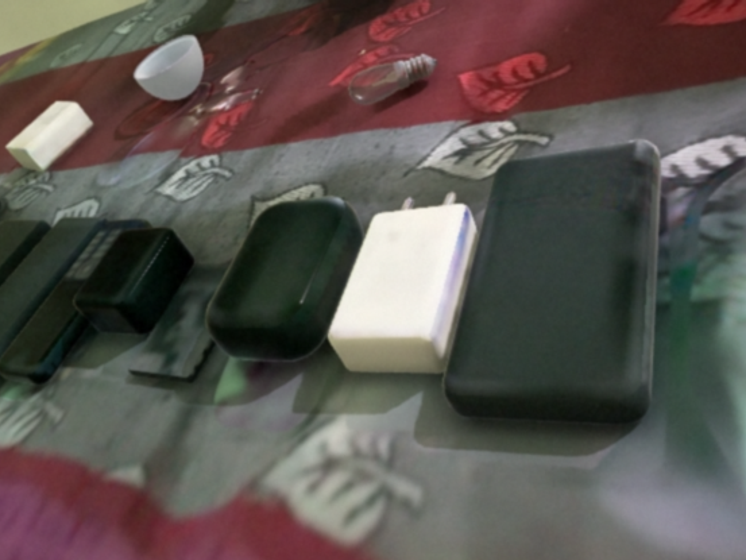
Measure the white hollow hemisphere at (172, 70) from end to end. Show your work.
Physical size ≈ 5.5 cm
Edges: (141, 86), (202, 56)
Apparent size = √((202 − 141)² + (86 − 56)²) = 68 px
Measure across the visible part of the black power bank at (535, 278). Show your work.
Physical size ≈ 6.4 cm
Edges: (468, 276), (655, 284)
Apparent size = √((655 − 468)² + (284 − 276)²) = 187 px
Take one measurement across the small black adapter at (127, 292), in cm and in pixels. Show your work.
Physical size ≈ 7.0 cm
Edges: (99, 331), (173, 230)
Apparent size = √((173 − 99)² + (331 − 230)²) = 125 px
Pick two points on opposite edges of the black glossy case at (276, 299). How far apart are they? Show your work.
Physical size ≈ 8.8 cm
Edges: (247, 360), (329, 195)
Apparent size = √((329 − 247)² + (360 − 195)²) = 184 px
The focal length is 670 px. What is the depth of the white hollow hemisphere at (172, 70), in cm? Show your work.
Distance from the camera = focal length × physical size ÷ apparent size = 670 × 5.5 ÷ 68 = 54.2 cm
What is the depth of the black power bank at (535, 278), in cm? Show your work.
Distance from the camera = focal length × physical size ÷ apparent size = 670 × 6.4 ÷ 187 = 22.9 cm
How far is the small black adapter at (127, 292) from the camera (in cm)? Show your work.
Distance from the camera = focal length × physical size ÷ apparent size = 670 × 7.0 ÷ 125 = 37.5 cm
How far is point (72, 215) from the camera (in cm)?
51.7
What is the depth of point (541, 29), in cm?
39.1
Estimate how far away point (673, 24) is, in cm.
33.8
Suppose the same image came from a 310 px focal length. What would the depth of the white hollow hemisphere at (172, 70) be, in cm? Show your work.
Distance from the camera = focal length × physical size ÷ apparent size = 310 × 5.5 ÷ 68 = 25.1 cm
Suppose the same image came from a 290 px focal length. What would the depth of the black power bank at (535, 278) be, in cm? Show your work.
Distance from the camera = focal length × physical size ÷ apparent size = 290 × 6.4 ÷ 187 = 9.9 cm
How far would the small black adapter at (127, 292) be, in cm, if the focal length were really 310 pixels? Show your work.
Distance from the camera = focal length × physical size ÷ apparent size = 310 × 7.0 ÷ 125 = 17.4 cm
